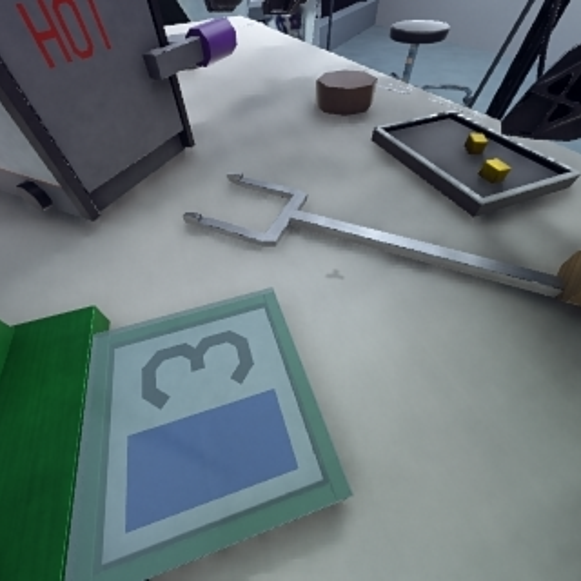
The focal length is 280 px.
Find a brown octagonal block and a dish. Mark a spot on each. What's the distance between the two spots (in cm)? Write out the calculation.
Brown octagonal block: pixel (349, 98), depth ≈ 20.7 cm
Dish: pixel (442, 157), depth ≈ 16.4 cm
Gap in the image plane ≈ 7.8 cm
Depth gap = 20.7 - 16.4 = 4.3 cm
Distance = √(gap in the image plane² + depth gap²) = √(7.8² + 4.3²) = 8.9 cm
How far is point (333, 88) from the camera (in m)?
0.21
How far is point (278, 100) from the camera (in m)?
0.24
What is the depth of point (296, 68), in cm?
30.1
